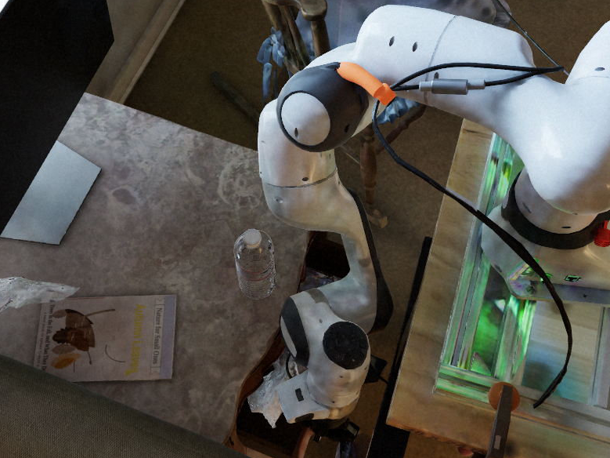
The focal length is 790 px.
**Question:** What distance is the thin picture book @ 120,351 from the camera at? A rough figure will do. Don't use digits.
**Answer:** four feet

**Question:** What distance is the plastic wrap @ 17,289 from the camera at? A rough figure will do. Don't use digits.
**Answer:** four feet

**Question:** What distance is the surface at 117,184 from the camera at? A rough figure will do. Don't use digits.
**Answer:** five feet

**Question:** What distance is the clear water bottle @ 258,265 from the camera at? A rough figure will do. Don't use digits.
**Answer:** four feet

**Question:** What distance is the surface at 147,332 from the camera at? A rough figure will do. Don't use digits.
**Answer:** four feet

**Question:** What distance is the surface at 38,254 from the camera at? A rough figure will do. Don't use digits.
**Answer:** five feet

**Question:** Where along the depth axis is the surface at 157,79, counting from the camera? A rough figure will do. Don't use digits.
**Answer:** seven feet

